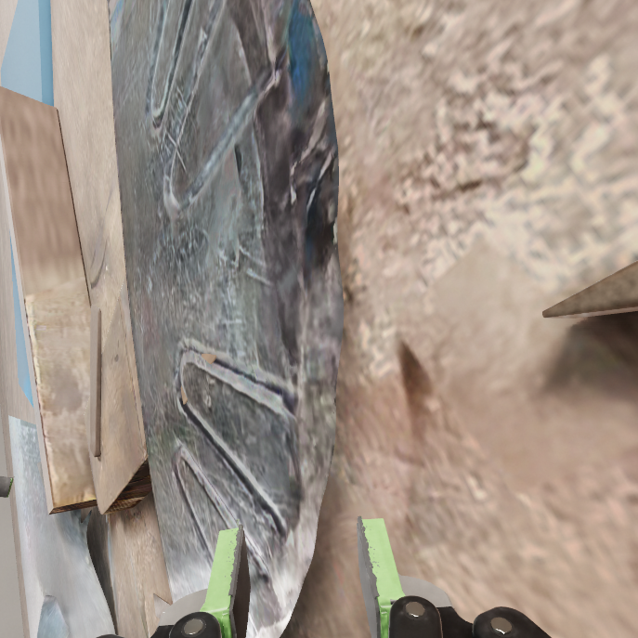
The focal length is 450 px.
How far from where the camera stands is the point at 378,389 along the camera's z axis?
209mm

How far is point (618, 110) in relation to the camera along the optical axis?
139 millimetres

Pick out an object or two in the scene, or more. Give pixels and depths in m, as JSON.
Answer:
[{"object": "thin flat bar", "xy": [96, 397], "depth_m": 0.487}, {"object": "light blue panel", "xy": [33, 53], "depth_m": 0.917}, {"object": "wooden plank", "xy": [58, 382], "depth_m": 0.594}, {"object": "half round metal sheet", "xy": [273, 278], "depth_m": 0.209}]

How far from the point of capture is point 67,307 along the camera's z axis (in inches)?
25.91

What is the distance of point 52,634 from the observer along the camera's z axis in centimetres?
95.0

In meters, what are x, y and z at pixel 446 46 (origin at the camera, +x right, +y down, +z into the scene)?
(0.047, -0.101, 0.186)

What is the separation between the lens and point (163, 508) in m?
0.344

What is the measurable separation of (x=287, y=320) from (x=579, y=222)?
11.3cm

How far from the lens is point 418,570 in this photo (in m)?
0.187

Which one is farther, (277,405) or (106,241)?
(106,241)

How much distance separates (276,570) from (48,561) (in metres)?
1.324

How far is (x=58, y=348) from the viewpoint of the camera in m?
0.619

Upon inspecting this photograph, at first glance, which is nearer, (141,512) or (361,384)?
(361,384)

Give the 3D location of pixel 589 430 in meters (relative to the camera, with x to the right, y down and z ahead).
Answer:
(0.083, 0.035, 0.138)

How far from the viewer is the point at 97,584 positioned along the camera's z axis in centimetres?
61.9

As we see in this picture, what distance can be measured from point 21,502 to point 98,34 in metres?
1.646

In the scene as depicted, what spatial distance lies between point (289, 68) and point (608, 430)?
7.04 inches

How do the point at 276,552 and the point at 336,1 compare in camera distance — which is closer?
the point at 276,552
